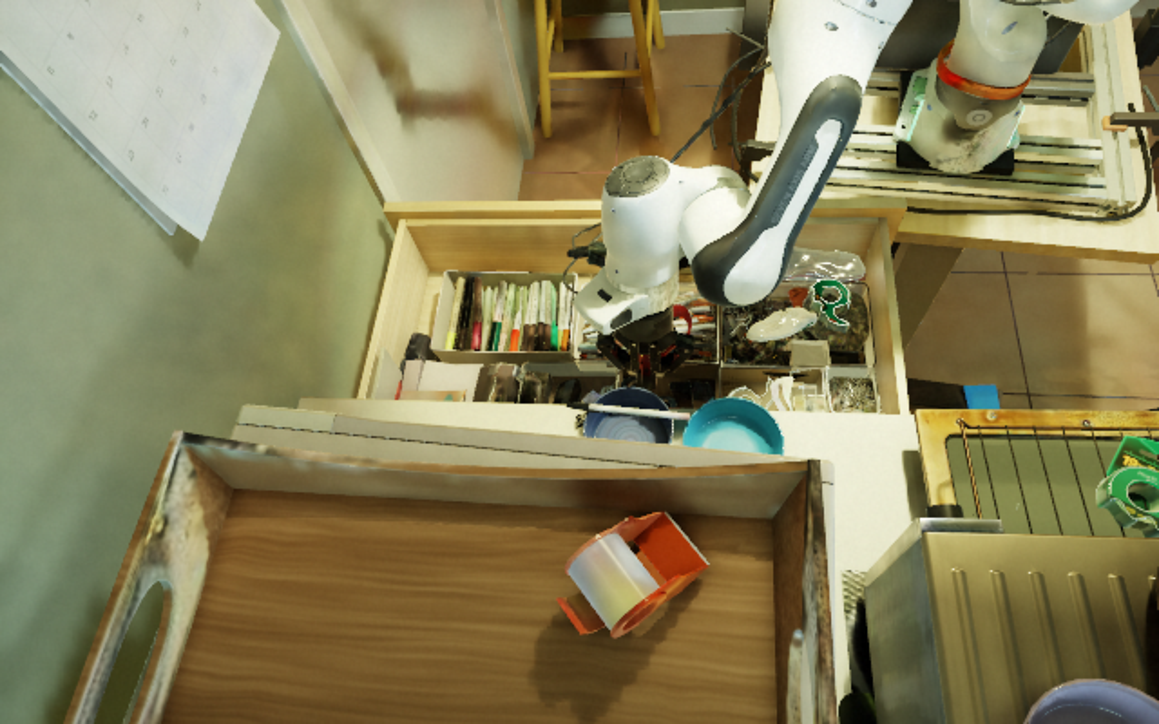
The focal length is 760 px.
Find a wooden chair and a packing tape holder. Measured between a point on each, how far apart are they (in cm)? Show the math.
Wooden chair: at (542, 29), depth ~ 213.0 cm
Packing tape holder: at (596, 571), depth ~ 51.8 cm
Difference across the image ~ 107.3 cm
Depth difference = 213.0 - 51.8 = 161.2 cm
Straight-line distance = sqrt(difference across the image**2 + depth difference**2) = sqrt(107.3**2 + 161.2**2) = 193.6 cm
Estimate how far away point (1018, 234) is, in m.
1.203
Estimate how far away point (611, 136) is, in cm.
243.2
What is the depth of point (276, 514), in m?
0.632
